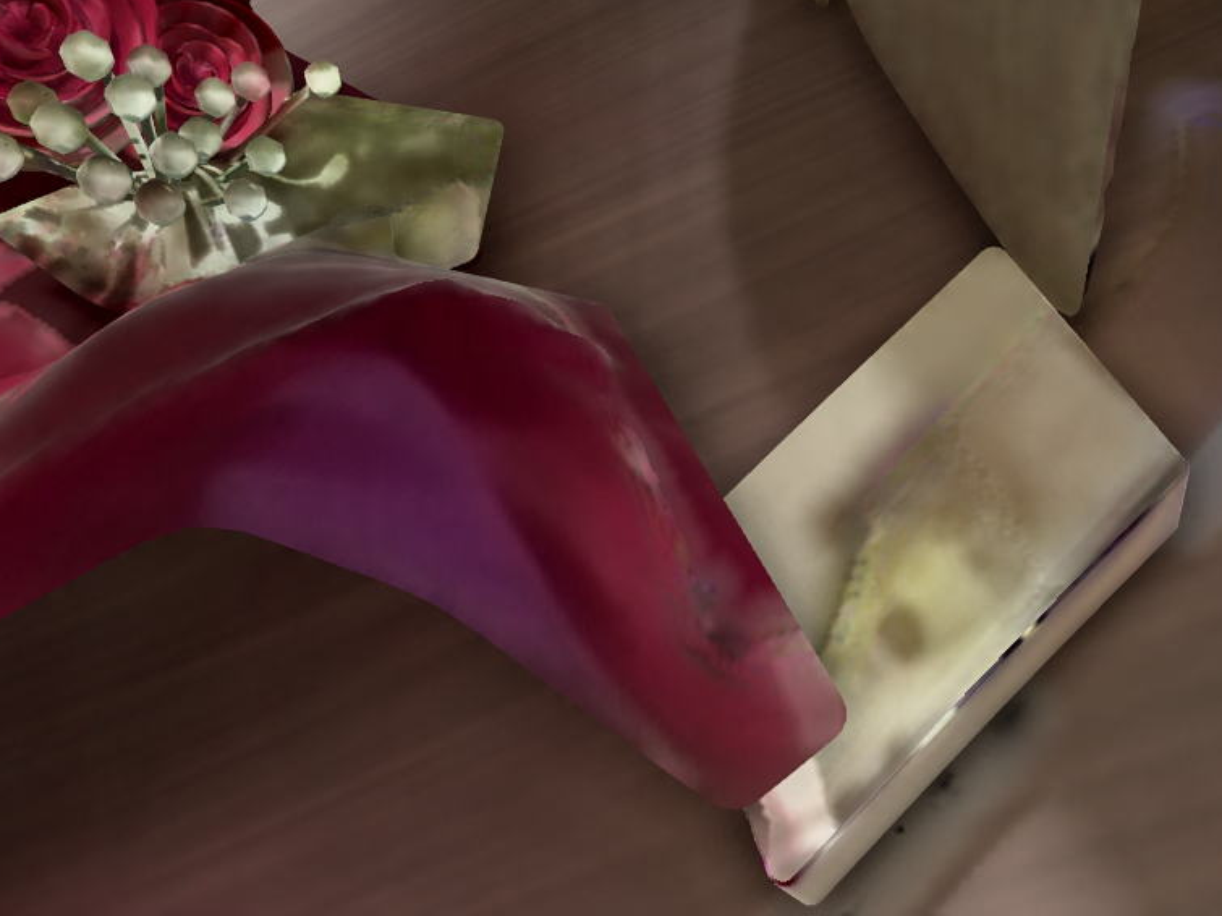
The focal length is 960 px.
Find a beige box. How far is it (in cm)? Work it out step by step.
Pixel: (971, 554)
Edges: (770, 453), (1017, 689)
Size in pixels = sqrt((1017 - 770)^2 + (689 - 453)^2) = 342 px
Real size: about 4.4 cm
Depth = focal length * real size / size in pixels = 960 * 4.4 / 342 = 12.4 cm
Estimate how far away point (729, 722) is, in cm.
10.2
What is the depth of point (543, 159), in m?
0.224
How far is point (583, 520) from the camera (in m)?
0.116
